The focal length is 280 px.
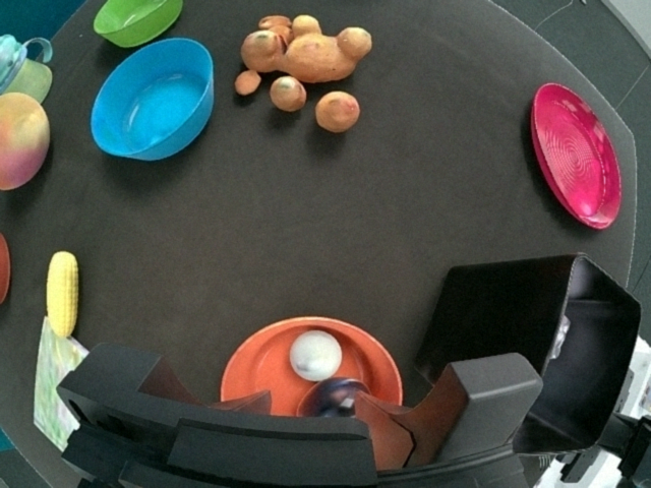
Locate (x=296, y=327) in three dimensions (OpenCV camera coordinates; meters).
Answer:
(-0.021, 0.061, 0.199)

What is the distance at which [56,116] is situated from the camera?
210mm

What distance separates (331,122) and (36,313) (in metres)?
0.364

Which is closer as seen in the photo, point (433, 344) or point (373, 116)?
point (433, 344)

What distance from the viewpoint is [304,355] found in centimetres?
17.0

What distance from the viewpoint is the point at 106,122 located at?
18.1 cm

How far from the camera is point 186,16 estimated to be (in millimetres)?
231

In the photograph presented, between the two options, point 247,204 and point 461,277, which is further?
point 247,204

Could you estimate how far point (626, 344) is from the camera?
0.096 metres

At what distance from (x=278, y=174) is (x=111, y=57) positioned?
28.4 centimetres

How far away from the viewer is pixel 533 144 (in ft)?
0.787

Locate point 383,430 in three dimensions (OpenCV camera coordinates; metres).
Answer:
(0.021, 0.066, 0.083)

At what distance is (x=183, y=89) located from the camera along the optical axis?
21.7cm

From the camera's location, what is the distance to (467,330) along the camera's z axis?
154mm

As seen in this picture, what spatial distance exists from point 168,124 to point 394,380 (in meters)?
0.276

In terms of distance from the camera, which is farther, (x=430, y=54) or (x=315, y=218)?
(x=430, y=54)

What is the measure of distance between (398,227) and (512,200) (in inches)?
4.98
